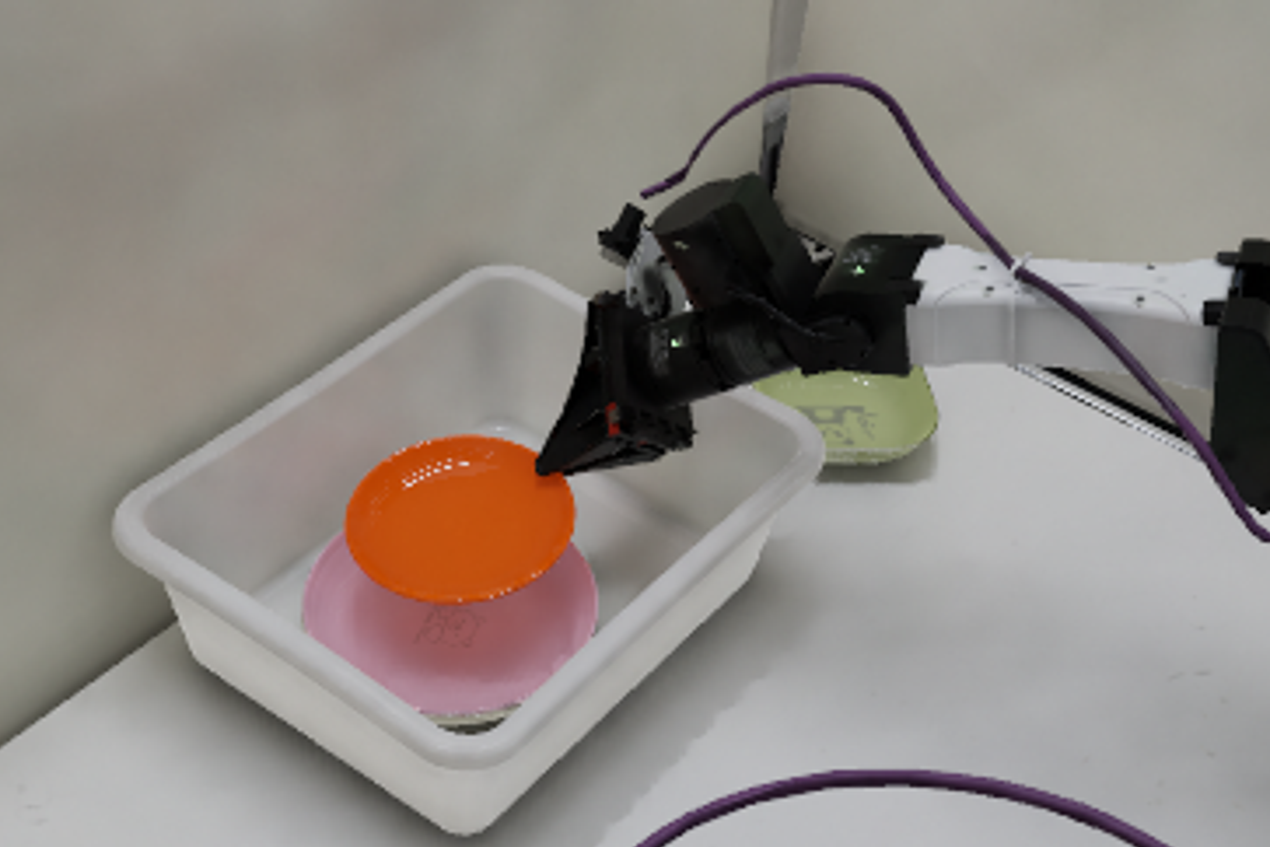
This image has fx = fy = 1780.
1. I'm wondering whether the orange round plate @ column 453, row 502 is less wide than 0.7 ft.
Yes
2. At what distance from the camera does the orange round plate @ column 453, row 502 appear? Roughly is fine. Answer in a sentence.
I'd say 4 ft.
